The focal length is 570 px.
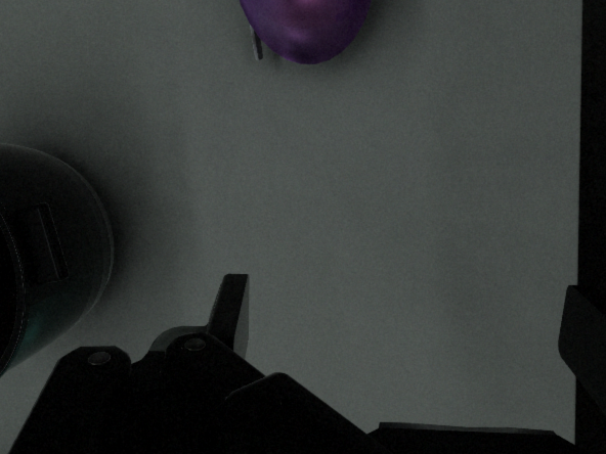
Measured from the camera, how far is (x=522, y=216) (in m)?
0.258

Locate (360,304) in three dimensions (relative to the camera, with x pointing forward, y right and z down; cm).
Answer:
(28.5, 2.8, 3.8)

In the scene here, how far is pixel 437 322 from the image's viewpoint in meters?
0.278

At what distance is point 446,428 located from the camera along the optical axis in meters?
0.101

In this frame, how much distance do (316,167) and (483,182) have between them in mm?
77

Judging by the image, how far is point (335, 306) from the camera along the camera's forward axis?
28.9 cm

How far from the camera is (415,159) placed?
0.263 meters

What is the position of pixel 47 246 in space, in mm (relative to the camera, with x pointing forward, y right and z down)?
(230, -106, 8)

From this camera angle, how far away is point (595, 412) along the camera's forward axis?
106.8 cm

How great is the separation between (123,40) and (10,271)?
153 mm

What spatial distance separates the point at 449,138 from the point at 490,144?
18mm

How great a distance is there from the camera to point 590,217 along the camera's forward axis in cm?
99.3

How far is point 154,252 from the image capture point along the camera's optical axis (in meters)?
0.306

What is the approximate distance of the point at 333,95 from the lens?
0.264 metres

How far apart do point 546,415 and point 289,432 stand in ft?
0.750

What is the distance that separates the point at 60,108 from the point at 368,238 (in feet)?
0.590

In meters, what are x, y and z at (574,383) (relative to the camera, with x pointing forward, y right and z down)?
(0.270, 0.123, 0.071)

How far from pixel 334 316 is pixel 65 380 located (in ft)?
0.645
